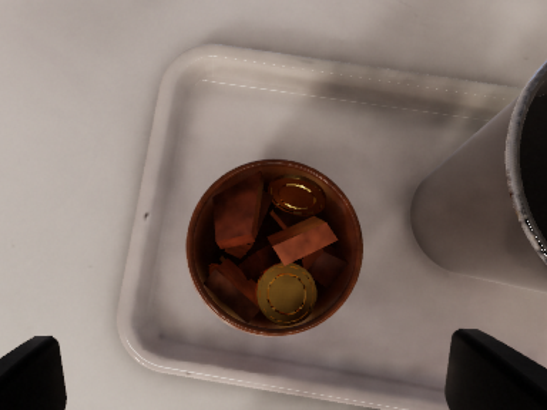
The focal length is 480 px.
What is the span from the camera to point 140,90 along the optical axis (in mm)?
266

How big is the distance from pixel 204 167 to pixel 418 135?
0.119m

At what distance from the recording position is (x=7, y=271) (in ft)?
0.816

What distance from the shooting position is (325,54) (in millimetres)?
275

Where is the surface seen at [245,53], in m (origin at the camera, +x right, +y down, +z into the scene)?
(-0.015, -0.082, 0.258)

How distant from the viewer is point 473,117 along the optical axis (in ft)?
0.886

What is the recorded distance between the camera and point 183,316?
0.248 meters

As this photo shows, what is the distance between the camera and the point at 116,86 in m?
0.266

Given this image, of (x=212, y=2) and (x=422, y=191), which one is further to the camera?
(x=212, y=2)

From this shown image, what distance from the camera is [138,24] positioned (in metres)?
0.272

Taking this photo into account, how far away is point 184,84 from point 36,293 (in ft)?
0.456

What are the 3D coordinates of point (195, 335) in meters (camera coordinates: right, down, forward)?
(-0.041, 0.068, 0.247)

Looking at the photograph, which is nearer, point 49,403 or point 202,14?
point 49,403

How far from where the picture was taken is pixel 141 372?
246mm

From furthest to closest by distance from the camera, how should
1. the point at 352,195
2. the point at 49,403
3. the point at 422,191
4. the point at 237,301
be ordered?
the point at 352,195, the point at 422,191, the point at 237,301, the point at 49,403

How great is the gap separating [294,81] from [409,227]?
3.98 inches

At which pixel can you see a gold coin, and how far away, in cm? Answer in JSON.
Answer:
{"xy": [278, 291], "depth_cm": 18.9}
